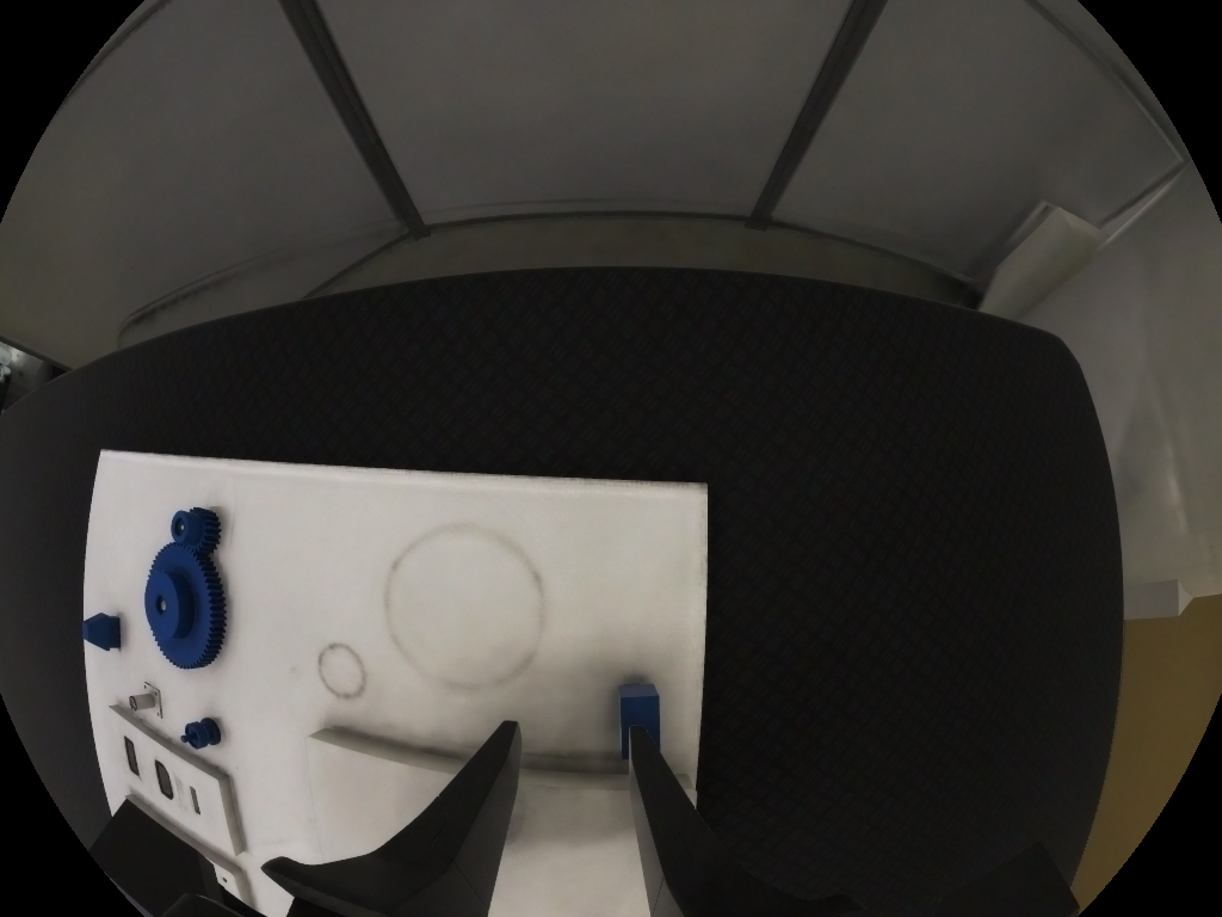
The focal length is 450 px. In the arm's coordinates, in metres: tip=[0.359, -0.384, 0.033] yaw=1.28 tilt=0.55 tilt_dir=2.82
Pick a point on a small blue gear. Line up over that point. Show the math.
Small blue gear: at (205, 525)
Going straight down, the gripper lands at: (580, 703)
Offset right in the picture ≈ -0.175 m
Offset up in the picture ≈ 0.055 m
Picture right, in the arm's axes = (cos(yaw), sin(yaw)) = (cos(1.28), sin(1.28)) = (0.287, 0.958)
Picture up, in the arm's axes = (-sin(yaw), cos(yaw)) = (-0.958, 0.287)
Move = offset right × picture right + offset up × picture up = -0.175 × (0.287, 0.958) + 0.055 × (-0.958, 0.287) = (-0.103, -0.152) m
New position = tip + move = (0.359, -0.384) + (-0.103, -0.152) = (0.256, -0.536) m
Length of the move = √((-0.103)² + (-0.152)²) = 0.184 m
Lined up before the move (within 0.02 m)? 0.184 ≥ 0.02, so no
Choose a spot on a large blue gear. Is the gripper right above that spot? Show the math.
Large blue gear: at (186, 642)
Going straight down, the gripper lands at: (580, 703)
Offset right in the picture ≈ -0.188 m
Offset up in the picture ≈ -0.002 m
Picture right, in the arm's axes = (cos(yaw), sin(yaw)) = (cos(1.28), sin(1.28)) = (0.287, 0.958)
Picture up, in the arm's axes = (-sin(yaw), cos(yaw)) = (-0.958, 0.287)
Move = offset right × picture right + offset up × picture up = -0.188 × (0.287, 0.958) + (-0.002) × (-0.958, 0.287) = (-0.052, -0.181) m
New position = tip + move = (0.359, -0.384) + (-0.052, -0.181) = (0.307, -0.565) m
Length of the move = √((-0.052)² + (-0.181)²) = 0.188 m
Lined up (within 0.02 m)? 0.188 ≥ 0.02, so no
